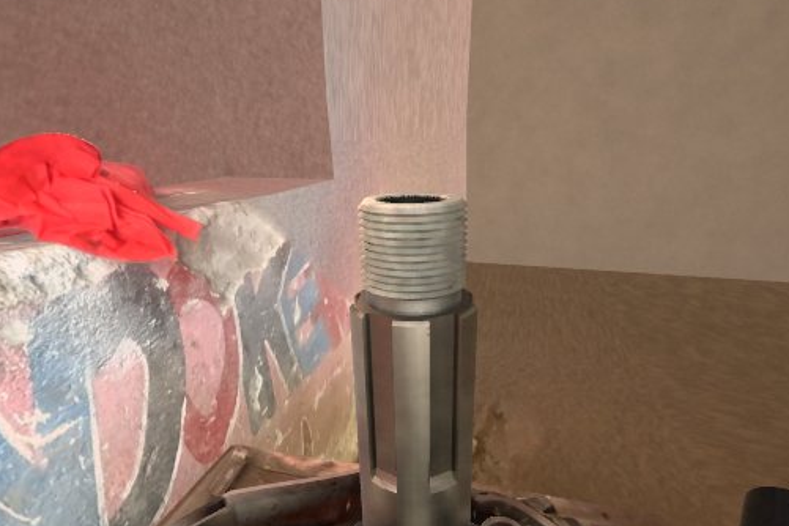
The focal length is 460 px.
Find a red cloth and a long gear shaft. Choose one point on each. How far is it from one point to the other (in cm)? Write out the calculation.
Red cloth: at (52, 202), depth ~ 43.2 cm
Long gear shaft: at (389, 323), depth ~ 6.8 cm
Offset in the image plane ~ 33.5 cm
Depth offset = 43.2 - 6.8 = 36.4 cm
Straight-line distance = sqrt(offset in the image plane**2 + depth offset**2) = sqrt(33.5**2 + 36.4**2) = 49.5 cm
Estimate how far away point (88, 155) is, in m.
0.429
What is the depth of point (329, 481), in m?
0.302
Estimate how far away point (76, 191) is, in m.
0.433
